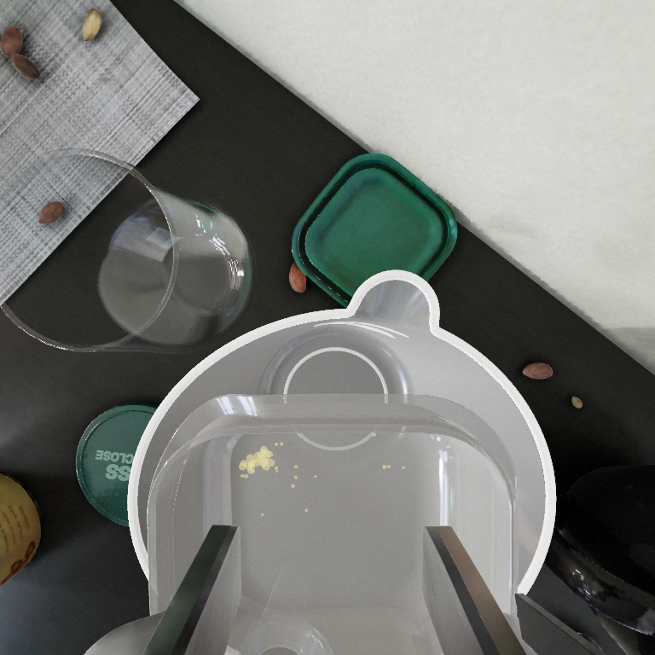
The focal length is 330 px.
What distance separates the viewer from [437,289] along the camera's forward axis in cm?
21.9

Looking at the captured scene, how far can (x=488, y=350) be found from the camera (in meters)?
0.222

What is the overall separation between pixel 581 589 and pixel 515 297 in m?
0.156

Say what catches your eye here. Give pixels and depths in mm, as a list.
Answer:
- almond [25, 66]: 203 mm
- clear stemless glass [177, 284]: 115 mm
- green square lid [344, 254]: 216 mm
- beige nut [95, 18]: 202 mm

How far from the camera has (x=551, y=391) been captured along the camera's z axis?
223 mm

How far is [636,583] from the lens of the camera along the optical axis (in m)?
0.155

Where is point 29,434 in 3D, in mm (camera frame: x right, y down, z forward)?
(-210, 75, 232)

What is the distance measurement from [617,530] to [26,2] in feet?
1.518

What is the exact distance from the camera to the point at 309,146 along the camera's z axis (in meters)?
0.214

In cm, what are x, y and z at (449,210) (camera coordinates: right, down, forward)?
(7.8, -7.4, 20.9)

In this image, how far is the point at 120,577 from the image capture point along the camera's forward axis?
239mm

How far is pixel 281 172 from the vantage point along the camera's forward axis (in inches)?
8.47

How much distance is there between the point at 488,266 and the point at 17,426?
0.342m

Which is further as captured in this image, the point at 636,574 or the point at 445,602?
the point at 636,574

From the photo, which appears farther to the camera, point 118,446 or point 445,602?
point 118,446

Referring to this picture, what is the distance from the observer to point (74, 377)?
228 mm

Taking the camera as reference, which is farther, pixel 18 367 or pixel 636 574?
pixel 18 367

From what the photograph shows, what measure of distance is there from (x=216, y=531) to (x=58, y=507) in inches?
9.21
